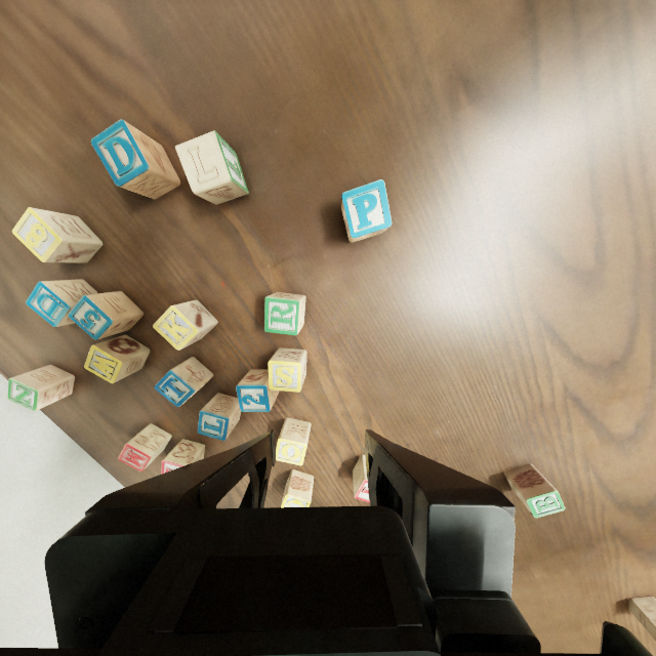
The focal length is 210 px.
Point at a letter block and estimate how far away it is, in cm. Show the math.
Position in the image: (290, 318)
Edges: (264, 313), (304, 313)
Size in the image = 304 − 264 = 40 px
True size ≈ 3.3 cm
Depth = focal length × true size ÷ size in the image = 210 × 3.3 ÷ 40 = 17.3 cm
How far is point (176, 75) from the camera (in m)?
0.151
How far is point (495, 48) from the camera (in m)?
0.137
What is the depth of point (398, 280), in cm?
18.3
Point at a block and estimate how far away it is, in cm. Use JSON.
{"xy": [97, 308], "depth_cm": 17.6}
